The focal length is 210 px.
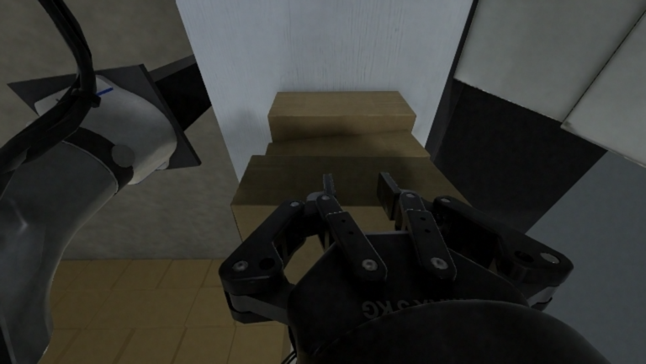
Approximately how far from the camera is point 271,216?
0.356 feet

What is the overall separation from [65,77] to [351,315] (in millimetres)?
559

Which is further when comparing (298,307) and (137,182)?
(137,182)

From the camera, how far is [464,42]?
0.340 meters

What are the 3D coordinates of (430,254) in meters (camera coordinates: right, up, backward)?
(0.040, -0.027, -0.079)

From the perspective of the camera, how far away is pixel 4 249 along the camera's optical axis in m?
0.209

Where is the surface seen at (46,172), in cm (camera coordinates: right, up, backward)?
(-31.4, 1.1, -23.9)

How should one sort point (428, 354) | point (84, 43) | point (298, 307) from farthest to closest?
1. point (84, 43)
2. point (298, 307)
3. point (428, 354)

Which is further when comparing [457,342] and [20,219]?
[20,219]

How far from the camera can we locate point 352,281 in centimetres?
7.6

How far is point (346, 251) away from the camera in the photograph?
8.2 cm

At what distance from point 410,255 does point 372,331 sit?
52 millimetres

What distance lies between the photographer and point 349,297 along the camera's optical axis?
71mm

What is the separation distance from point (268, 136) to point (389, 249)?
402 millimetres

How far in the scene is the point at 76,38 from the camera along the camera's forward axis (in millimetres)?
92

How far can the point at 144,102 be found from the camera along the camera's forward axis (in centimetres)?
36.7

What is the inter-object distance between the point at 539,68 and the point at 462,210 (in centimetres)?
23.4
